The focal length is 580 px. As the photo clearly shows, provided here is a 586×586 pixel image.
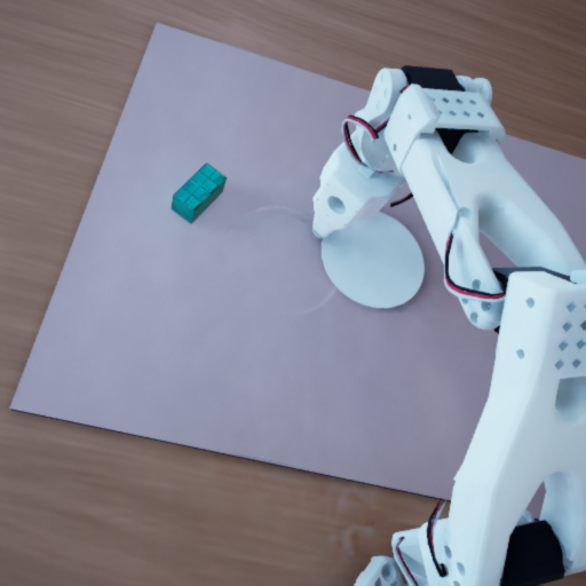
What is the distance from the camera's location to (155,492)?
1.175 ft

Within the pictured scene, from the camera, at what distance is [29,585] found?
322 mm

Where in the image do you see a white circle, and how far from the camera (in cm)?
[375, 276], 46.1 cm

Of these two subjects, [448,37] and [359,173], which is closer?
[359,173]

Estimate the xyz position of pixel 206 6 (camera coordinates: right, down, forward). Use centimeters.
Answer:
(-8.1, -26.7, 53.7)

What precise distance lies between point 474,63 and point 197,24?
0.291m

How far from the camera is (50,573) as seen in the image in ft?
1.071

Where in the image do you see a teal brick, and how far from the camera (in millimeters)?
(192, 207), 420 millimeters

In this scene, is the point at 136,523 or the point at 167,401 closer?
the point at 136,523

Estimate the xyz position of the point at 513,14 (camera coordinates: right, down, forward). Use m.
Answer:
(0.253, -0.320, 0.662)

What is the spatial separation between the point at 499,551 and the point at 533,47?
0.591m

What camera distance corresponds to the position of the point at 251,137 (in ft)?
1.596

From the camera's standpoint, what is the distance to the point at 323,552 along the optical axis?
0.371 m

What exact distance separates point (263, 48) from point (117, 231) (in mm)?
238

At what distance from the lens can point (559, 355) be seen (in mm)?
213

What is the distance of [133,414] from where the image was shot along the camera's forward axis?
1.218ft

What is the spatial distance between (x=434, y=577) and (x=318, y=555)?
10.6 centimetres

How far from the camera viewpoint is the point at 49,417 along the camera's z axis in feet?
1.174

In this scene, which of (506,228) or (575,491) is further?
(506,228)
